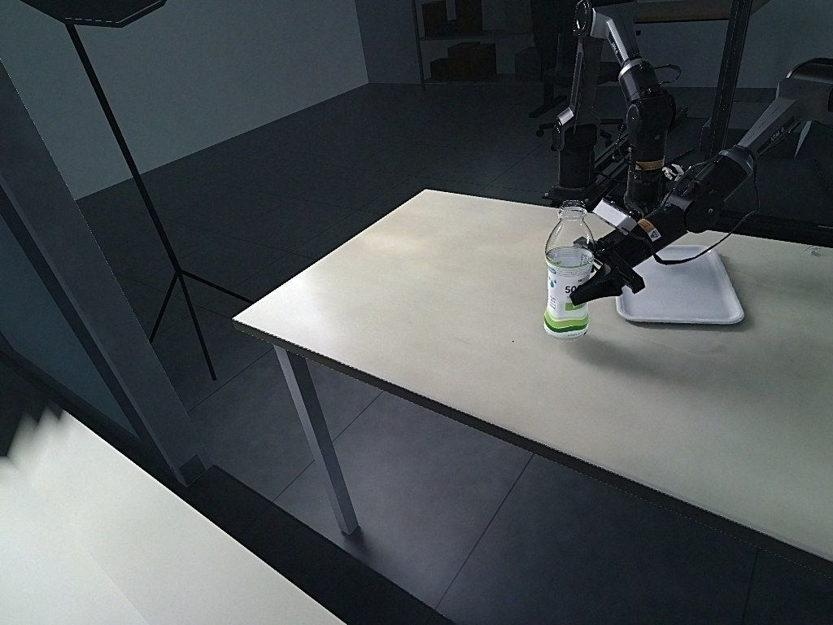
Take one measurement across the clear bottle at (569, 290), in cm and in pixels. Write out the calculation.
Real span ≈ 22.2 cm
Endpoints: (569, 341), (570, 200)
Span in the image = √((570 − 569)² + (341 − 200)²) = 141 px
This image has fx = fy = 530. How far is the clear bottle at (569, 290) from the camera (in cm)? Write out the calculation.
Depth = focal length × real span ÷ span in the image = 530 × 22.2 ÷ 141 = 83.4 cm
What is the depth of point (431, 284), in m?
1.096
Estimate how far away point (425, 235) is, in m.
1.284
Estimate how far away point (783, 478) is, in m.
0.631
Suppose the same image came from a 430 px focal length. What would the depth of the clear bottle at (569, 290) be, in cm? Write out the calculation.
Depth = focal length × real span ÷ span in the image = 430 × 22.2 ÷ 141 = 67.7 cm
